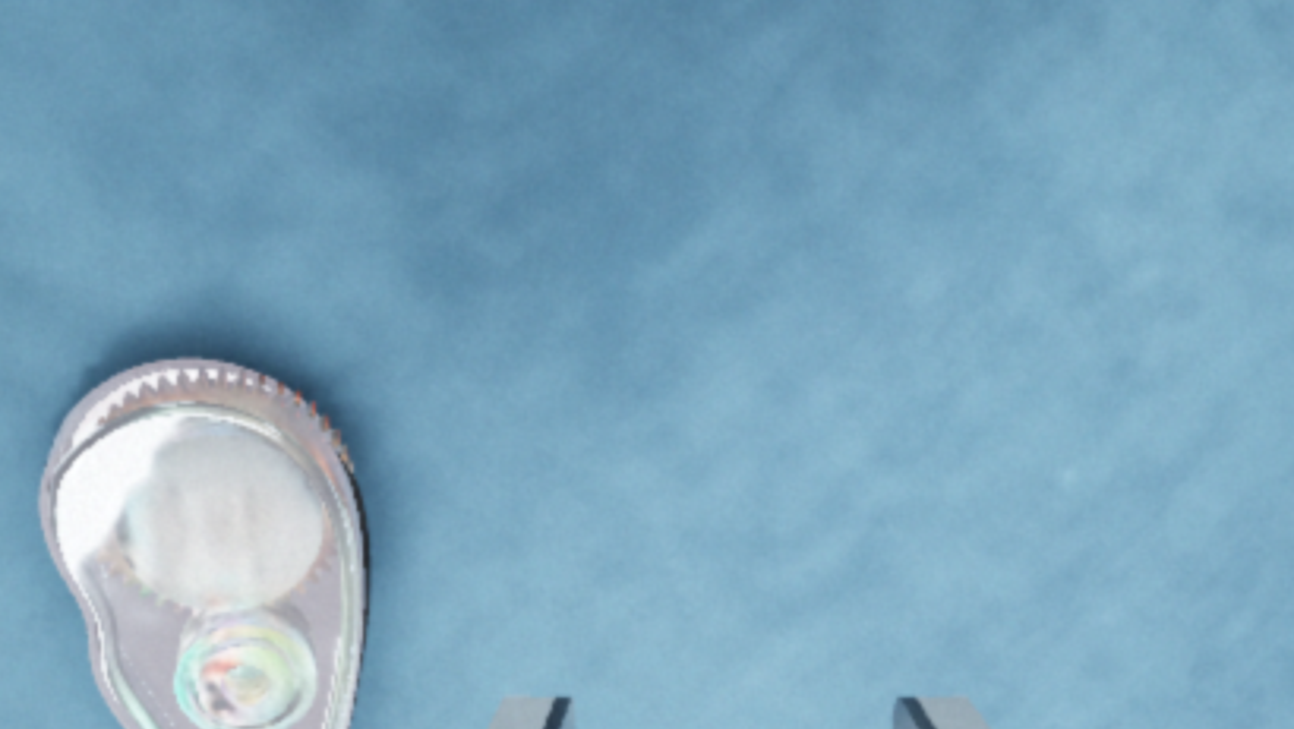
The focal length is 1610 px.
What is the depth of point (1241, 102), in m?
0.227
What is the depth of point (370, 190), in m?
0.210
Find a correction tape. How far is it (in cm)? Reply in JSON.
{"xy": [175, 541], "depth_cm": 21.1}
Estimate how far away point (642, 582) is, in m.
0.246
